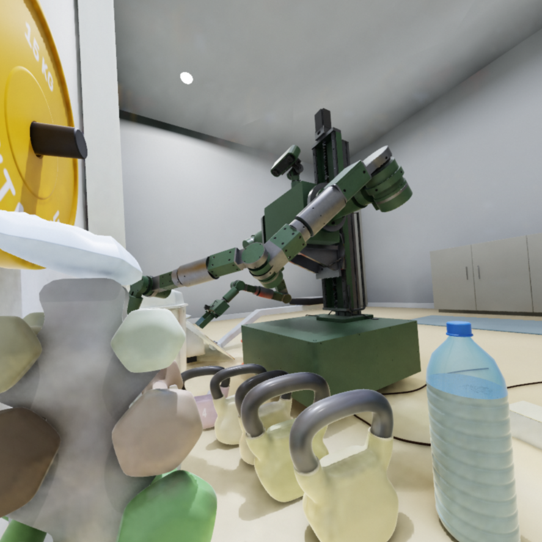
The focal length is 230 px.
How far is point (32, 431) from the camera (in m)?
0.164
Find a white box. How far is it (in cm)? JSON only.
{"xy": [523, 415], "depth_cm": 52.2}
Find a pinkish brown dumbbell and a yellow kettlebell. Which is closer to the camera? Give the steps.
Pinkish brown dumbbell: at (140, 435), depth ≈ 18.7 cm
Yellow kettlebell: at (346, 482), depth ≈ 33.0 cm
Comparison: 18.7 < 33.0
Closer: pinkish brown dumbbell
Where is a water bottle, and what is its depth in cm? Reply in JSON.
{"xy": [479, 437], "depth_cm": 30.9}
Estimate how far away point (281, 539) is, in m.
0.352
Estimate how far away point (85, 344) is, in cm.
19.9
